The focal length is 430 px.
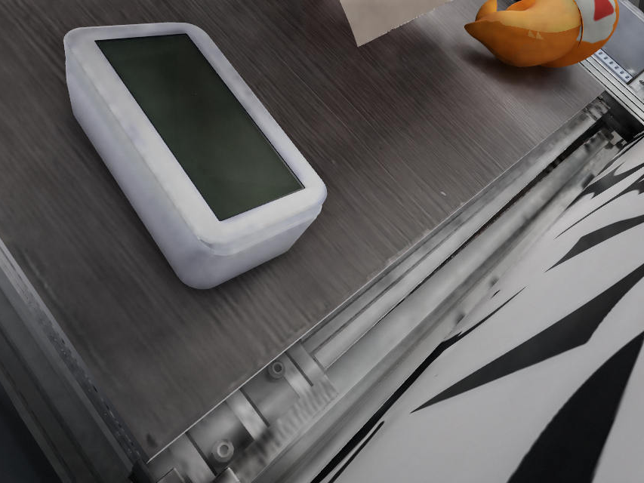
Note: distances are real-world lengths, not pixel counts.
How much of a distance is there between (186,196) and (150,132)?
0.116 ft

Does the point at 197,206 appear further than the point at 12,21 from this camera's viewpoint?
No

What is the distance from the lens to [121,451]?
0.648ft

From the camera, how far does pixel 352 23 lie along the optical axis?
30.9 cm

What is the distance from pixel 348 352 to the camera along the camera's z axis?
0.908 ft

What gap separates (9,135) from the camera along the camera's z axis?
20.9 centimetres

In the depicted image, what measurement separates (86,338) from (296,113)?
199 millimetres

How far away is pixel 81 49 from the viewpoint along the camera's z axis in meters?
0.194

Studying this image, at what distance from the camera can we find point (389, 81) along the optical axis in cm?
38.3

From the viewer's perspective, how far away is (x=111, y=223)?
205 mm

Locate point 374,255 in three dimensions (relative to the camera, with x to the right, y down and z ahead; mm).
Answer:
(32, 8, 263)

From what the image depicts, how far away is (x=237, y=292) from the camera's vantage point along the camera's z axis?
212 millimetres

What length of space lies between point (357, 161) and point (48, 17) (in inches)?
8.24

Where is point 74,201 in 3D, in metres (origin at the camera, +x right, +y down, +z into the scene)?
(-0.117, -0.019, 0.204)

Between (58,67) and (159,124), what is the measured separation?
10.2 cm

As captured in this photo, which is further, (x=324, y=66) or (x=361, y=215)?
(x=324, y=66)

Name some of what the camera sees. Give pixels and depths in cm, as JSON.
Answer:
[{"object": "white digital clock", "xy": [191, 109], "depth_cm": 20.4}]

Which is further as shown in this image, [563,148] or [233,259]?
[563,148]
